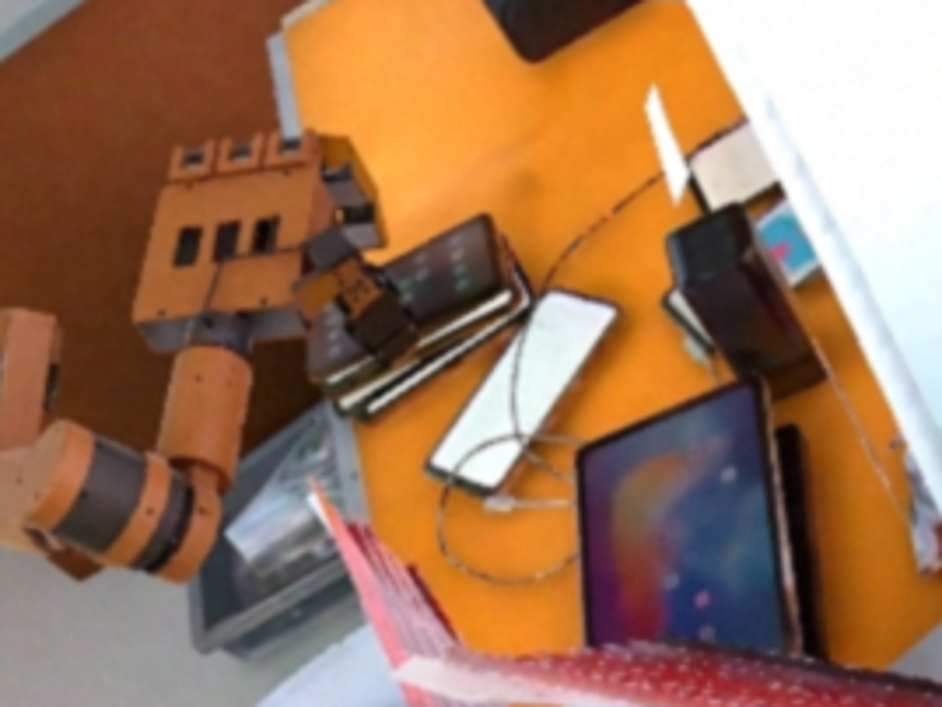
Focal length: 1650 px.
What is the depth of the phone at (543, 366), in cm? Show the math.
True span ≈ 10.3 cm
Opposite edges: (514, 410), (590, 298)
Apparent span = √((590 − 514)² + (410 − 298)²) = 135 px
Distance from the camera = focal length × true span ÷ apparent span = 1650 × 10.3 ÷ 135 = 125.9 cm
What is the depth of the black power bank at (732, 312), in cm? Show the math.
True span ≈ 6.1 cm
Opposite edges: (703, 330), (787, 282)
Apparent span = √((787 − 703)² + (330 − 282)²) = 97 px
Distance from the camera = focal length × true span ÷ apparent span = 1650 × 6.1 ÷ 97 = 103.8 cm
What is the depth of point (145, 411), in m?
2.518
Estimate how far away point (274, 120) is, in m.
2.185
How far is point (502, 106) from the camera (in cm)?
141.2
